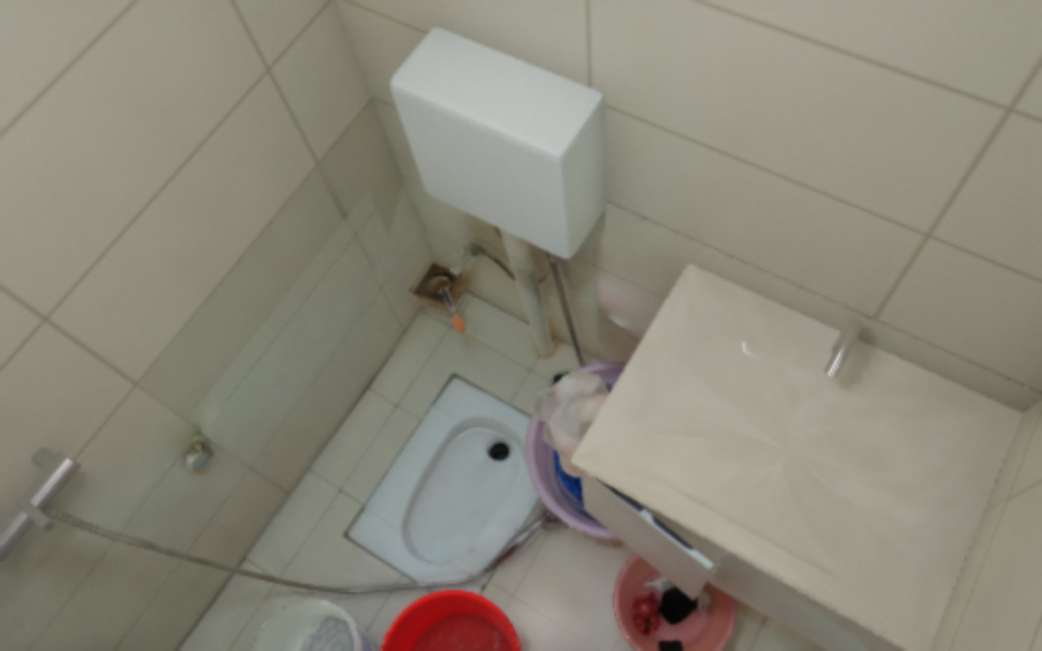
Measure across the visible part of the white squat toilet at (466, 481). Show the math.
True size ≈ 58.1 cm
Opposite edges: (406, 575), (515, 406)
Size in the image = sqrt((515 - 406)^2 + (575 - 406)^2) = 201 px
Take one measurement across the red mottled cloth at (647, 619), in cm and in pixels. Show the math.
True size ≈ 10.1 cm
Opposite edges: (647, 594), (647, 634)
Size in the image = 634 - 594 = 40 px
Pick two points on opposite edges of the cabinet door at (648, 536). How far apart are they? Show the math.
True size ≈ 33.5 cm
Opposite edges: (580, 479), (704, 583)
Size in the image = sqrt((704 - 580)^2 + (583 - 479)^2) = 162 px
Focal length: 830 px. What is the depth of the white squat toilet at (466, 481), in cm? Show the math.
Distance from the camera = focal length * true size / size in the image = 830 * 58.1 / 201 = 239.9 cm
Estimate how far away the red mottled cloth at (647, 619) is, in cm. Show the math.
Distance from the camera = focal length * true size / size in the image = 830 * 10.1 / 40 = 209.6 cm
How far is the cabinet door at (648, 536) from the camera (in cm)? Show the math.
Distance from the camera = focal length * true size / size in the image = 830 * 33.5 / 162 = 171.6 cm
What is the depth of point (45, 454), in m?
1.530
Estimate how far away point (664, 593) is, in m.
2.242
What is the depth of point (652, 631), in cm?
218.7
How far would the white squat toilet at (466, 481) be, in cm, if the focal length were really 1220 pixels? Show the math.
Distance from the camera = focal length * true size / size in the image = 1220 * 58.1 / 201 = 352.6 cm
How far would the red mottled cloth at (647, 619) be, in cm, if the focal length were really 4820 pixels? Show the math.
Distance from the camera = focal length * true size / size in the image = 4820 * 10.1 / 40 = 1217.0 cm
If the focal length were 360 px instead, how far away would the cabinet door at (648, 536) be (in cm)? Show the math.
Distance from the camera = focal length * true size / size in the image = 360 * 33.5 / 162 = 74.4 cm
